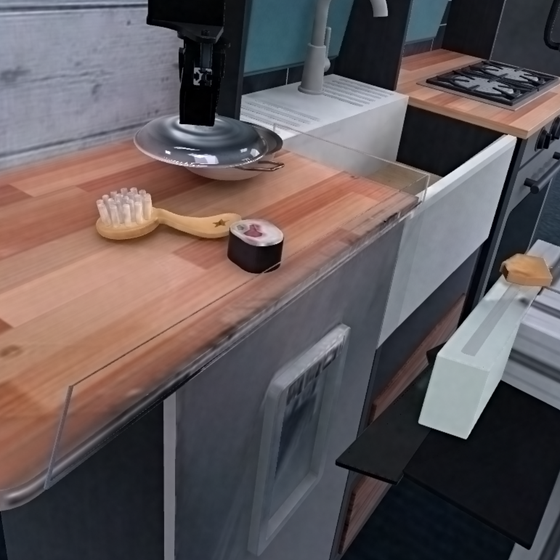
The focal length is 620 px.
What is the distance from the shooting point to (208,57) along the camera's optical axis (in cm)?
35.5

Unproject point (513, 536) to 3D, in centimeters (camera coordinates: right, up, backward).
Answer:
(8.9, -9.7, -23.6)

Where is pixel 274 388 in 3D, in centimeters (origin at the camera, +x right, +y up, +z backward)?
(-0.3, -7.0, -40.9)

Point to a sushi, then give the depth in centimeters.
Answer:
[258,255], 37.7 centimeters

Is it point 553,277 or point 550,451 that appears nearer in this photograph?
point 550,451

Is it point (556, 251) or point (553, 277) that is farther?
point (556, 251)

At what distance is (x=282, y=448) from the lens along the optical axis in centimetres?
47.5

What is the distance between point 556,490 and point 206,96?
327 millimetres

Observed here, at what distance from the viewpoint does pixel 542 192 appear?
1.05m

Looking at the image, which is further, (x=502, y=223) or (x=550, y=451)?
(x=502, y=223)

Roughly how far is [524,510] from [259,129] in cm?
38.0

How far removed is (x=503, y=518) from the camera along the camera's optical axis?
242 mm

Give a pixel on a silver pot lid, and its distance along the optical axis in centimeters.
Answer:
[214,151], 39.7 centimeters

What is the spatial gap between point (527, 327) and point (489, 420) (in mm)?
48

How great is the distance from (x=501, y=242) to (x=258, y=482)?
0.60 metres

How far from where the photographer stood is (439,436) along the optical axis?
275mm

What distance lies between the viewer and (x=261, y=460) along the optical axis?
1.448 ft

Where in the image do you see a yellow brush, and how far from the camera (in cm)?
[131,219], 39.3 cm

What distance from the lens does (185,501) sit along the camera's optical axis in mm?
372

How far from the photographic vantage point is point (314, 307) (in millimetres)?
421
